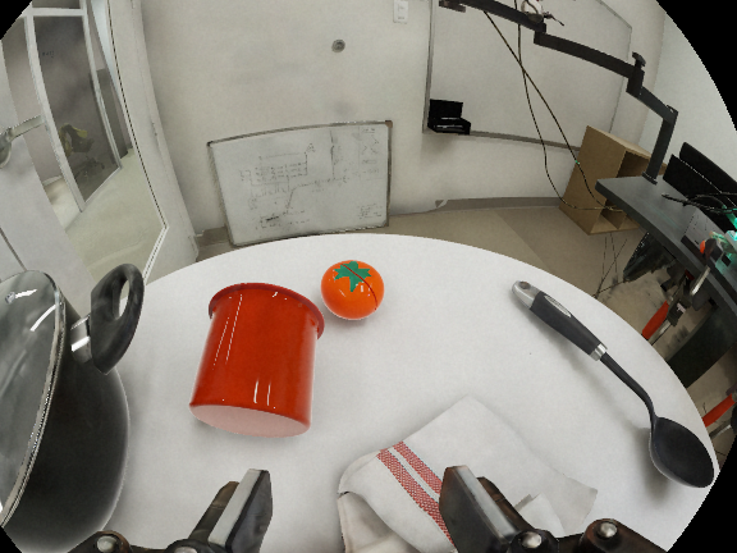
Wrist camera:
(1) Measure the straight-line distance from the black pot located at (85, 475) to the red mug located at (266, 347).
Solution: Approximately 159 mm.
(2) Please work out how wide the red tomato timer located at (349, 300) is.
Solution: That'd be about 57 mm.
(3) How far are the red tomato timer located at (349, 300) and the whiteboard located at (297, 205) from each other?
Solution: About 1317 mm, straight-line.
